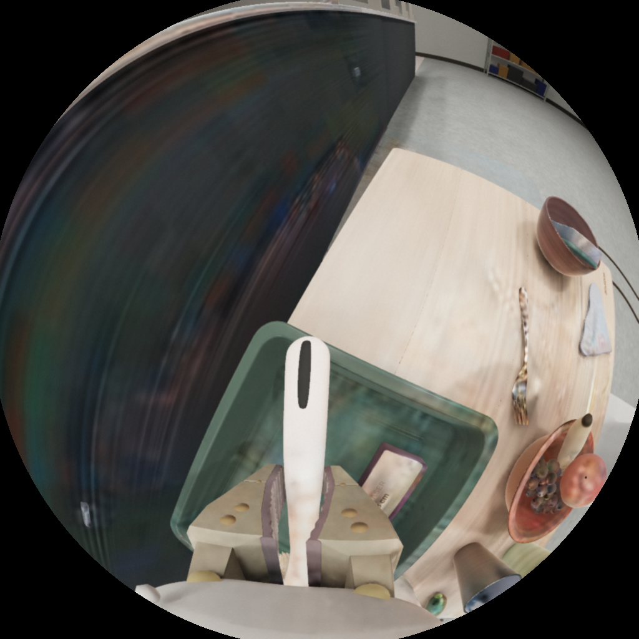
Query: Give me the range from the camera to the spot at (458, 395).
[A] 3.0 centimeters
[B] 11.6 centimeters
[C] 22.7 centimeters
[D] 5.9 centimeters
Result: C
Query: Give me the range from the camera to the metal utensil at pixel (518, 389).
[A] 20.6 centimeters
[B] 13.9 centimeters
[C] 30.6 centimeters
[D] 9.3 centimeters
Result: A
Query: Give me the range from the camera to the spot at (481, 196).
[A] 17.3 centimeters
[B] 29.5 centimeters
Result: B
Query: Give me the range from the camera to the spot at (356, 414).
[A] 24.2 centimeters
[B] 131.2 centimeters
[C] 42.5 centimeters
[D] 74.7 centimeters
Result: A
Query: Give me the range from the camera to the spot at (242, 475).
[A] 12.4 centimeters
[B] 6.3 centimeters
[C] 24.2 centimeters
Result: C
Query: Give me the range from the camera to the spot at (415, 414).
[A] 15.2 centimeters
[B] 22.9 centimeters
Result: B
